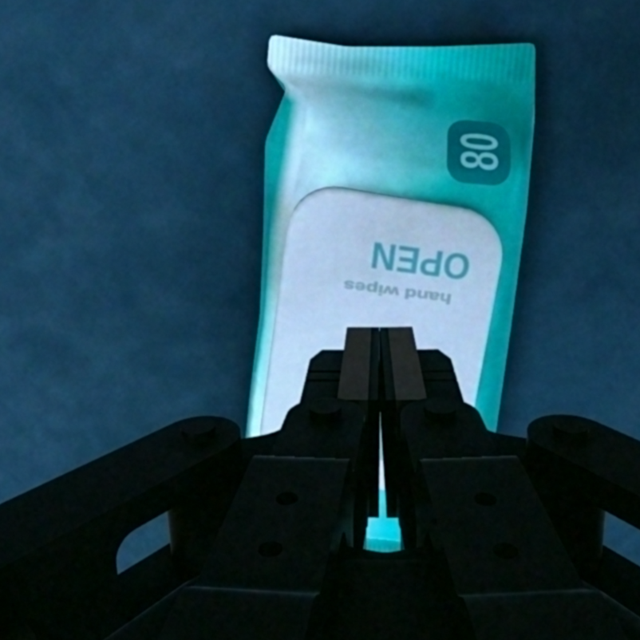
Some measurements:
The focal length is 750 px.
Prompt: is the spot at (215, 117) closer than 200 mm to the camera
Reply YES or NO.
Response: NO

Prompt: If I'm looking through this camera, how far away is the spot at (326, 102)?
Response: 248 mm

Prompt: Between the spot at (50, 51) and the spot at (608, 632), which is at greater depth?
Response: the spot at (50, 51)

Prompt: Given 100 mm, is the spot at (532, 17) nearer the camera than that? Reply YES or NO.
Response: NO

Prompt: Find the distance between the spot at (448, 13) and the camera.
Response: 257 mm

